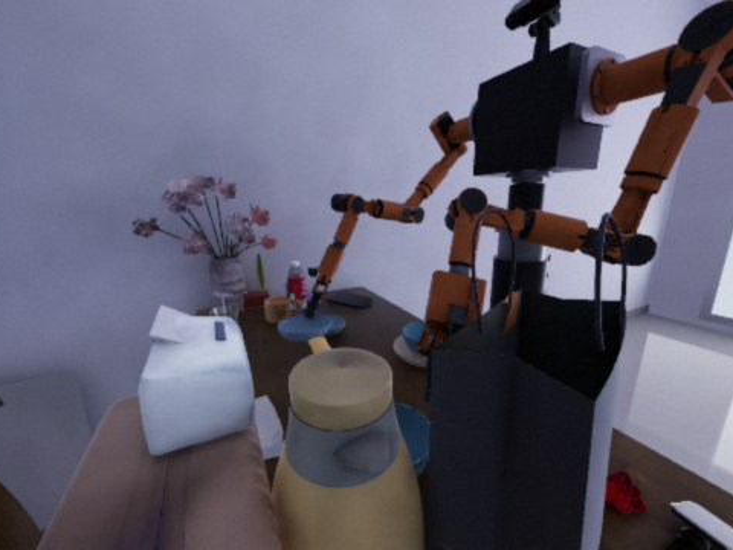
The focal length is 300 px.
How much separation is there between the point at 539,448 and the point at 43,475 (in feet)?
5.56

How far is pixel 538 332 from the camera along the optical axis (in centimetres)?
38.2

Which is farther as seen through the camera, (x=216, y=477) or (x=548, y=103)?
(x=548, y=103)

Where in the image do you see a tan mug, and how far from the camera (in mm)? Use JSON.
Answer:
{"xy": [275, 307], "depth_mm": 1087}

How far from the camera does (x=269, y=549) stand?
0.608 ft

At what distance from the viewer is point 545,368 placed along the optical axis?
0.38 meters

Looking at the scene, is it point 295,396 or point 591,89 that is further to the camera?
point 591,89

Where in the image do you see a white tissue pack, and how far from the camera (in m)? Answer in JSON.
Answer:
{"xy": [199, 373], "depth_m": 0.253}

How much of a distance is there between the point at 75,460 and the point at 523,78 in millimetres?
1966

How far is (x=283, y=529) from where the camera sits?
0.712ft

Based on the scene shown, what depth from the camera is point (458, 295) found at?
0.47 metres

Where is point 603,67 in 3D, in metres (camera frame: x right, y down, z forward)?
(0.534, -0.463, 0.674)

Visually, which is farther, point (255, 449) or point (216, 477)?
point (255, 449)

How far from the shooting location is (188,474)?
0.23m

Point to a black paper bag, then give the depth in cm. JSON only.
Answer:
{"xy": [526, 440], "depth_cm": 20.8}

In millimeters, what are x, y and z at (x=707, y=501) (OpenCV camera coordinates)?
(489, 326, 426)

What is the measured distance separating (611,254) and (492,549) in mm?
510

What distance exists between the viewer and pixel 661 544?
375 millimetres

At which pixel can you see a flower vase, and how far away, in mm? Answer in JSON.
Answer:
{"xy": [223, 268], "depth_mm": 1140}

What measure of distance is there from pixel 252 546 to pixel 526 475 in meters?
0.18

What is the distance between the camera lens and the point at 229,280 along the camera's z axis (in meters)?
1.16
